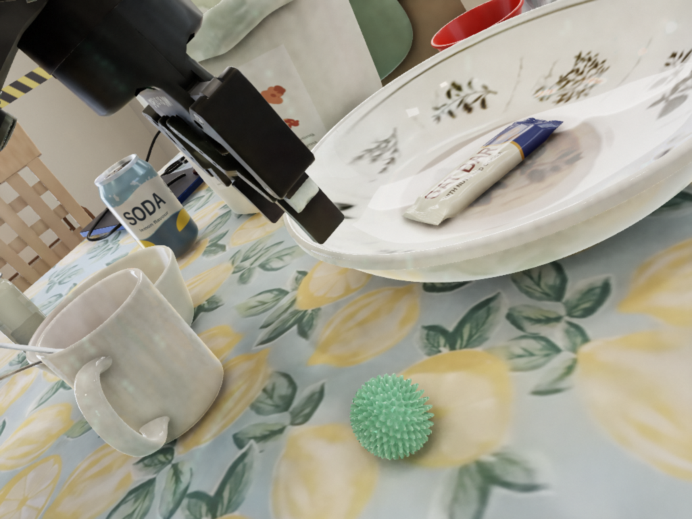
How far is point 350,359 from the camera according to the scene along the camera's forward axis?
37.0 centimetres

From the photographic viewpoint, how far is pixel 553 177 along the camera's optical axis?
0.39 m

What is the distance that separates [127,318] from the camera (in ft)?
1.17

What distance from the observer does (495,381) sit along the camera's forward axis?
29.8 cm

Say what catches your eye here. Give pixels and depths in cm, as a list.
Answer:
- green ball (389, 430): 27.2 cm
- wrapped bar (468, 190): 40.9 cm

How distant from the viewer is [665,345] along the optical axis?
263mm

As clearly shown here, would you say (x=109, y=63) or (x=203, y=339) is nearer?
(x=109, y=63)

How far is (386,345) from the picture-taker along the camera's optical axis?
0.36m

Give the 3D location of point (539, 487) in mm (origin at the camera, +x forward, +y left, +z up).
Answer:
(242, -81, -96)

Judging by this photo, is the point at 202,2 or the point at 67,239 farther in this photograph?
the point at 67,239

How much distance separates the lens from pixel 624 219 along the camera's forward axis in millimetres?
286

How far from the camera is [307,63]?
0.52 m

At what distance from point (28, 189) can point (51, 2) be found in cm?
118.0

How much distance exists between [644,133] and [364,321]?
219 millimetres

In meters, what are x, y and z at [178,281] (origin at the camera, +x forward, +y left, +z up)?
(0.496, 0.144, -0.019)

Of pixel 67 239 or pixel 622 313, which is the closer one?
pixel 622 313

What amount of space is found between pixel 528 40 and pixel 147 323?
396mm
